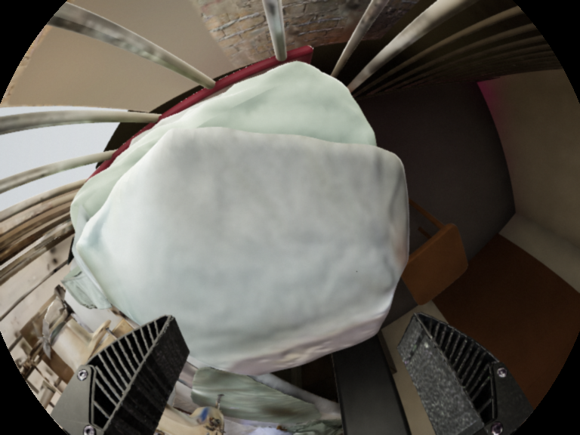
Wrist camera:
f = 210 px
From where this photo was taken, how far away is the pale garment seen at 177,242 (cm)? Close to 17.5 cm.
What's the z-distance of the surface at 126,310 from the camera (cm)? Approximately 21.5 cm.
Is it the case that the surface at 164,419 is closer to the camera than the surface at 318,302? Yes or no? no
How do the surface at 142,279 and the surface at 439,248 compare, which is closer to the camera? The surface at 142,279 is closer.
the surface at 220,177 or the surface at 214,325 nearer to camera Looks like the surface at 220,177.
